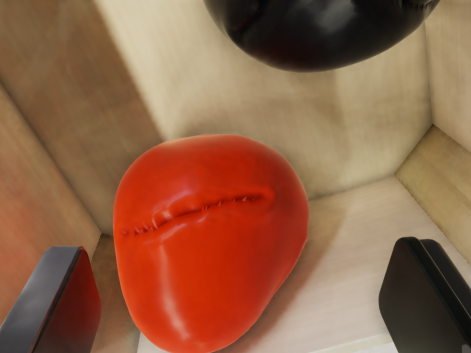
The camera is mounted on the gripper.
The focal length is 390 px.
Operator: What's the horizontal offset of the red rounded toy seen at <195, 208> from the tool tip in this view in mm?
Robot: Left by 11 millimetres.
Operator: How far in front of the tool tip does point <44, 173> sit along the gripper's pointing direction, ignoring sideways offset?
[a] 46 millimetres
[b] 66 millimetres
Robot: a
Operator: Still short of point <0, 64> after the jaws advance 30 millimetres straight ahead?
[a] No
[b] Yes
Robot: b
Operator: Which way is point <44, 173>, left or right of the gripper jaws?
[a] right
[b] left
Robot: b
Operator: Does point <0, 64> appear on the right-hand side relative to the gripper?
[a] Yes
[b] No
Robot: b
